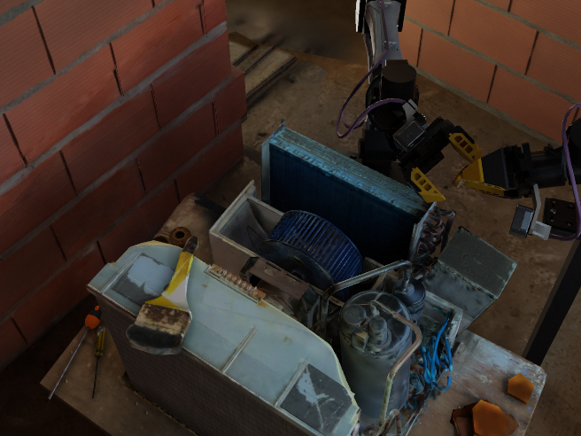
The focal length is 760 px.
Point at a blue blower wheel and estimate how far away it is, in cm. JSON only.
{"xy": [325, 266], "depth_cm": 125.7}
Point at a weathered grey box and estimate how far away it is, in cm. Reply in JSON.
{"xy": [469, 262], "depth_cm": 121.1}
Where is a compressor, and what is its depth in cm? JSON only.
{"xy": [377, 389], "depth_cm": 119.9}
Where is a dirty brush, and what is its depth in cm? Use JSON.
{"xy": [170, 308], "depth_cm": 105.4}
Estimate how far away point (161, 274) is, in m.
1.111
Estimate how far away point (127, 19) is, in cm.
179.3
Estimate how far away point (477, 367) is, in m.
1.374
